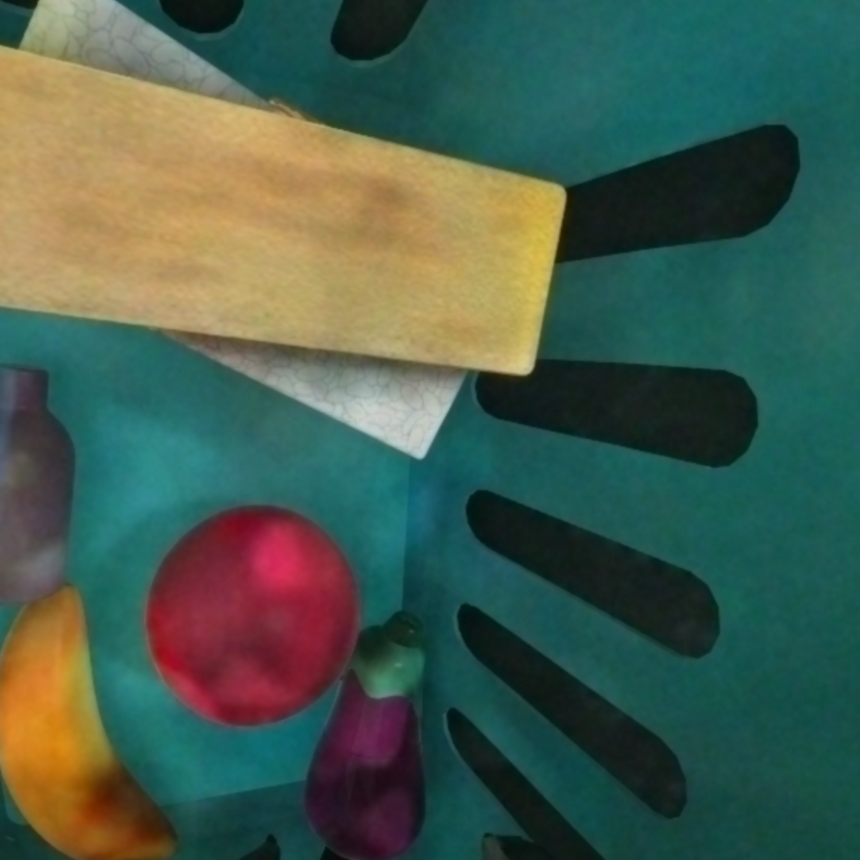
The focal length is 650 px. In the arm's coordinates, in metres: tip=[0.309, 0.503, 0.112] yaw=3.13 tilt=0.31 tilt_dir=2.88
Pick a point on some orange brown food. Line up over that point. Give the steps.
Orange brown food: at (65, 731)
Spot straight below the gripper: (355, 776)
Offset right in the picture ~ -0.061 m
Offset up in the picture ~ 0.020 m
Picture right, in the arm's axes = (cos(yaw), sin(yaw)) = (cos(3.13), sin(3.13)) = (-1.000, 0.012)
Picture up, in the arm's axes = (-sin(yaw), cos(yaw)) = (-0.012, -1.000)
Move = offset right * picture right + offset up * picture up = -0.061 * (-1.000, 0.012) + 0.020 * (-0.012, -1.000) = (0.061, -0.021) m
Goal = tip + move = (0.309, 0.503) + (0.061, -0.021) = (0.370, 0.482) m
Distance to move = sqrt(0.061**2 + (-0.021)**2) = 0.065 m
Lined up before moving (within 0.02 m)? 0.065 >= 0.02, so no
